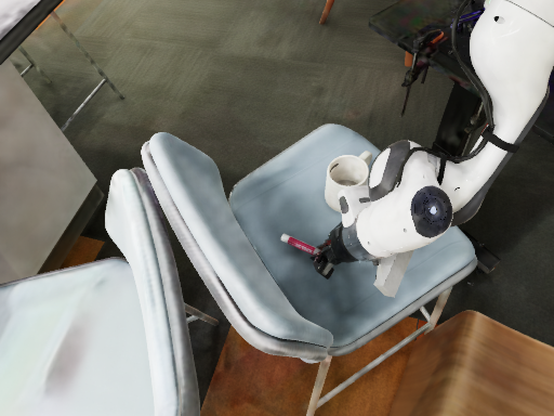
Tell which is farther away: the marker located at x=287, y=237 or point x=205, y=96.

Point x=205, y=96

Tell which is farther away: point x=483, y=218 or point x=462, y=128.

Point x=483, y=218

Tell which is farther away: point x=43, y=289 or point x=334, y=88.

Point x=334, y=88

Tell which is farther away: point x=229, y=120 or point x=250, y=206.

Point x=229, y=120

How far does point x=483, y=218 sit from the marker located at x=287, y=237? Give it in feet.

Approximately 3.4 feet

How far is point x=205, y=96 from point x=462, y=128? Give it in feet.

Approximately 4.4 feet

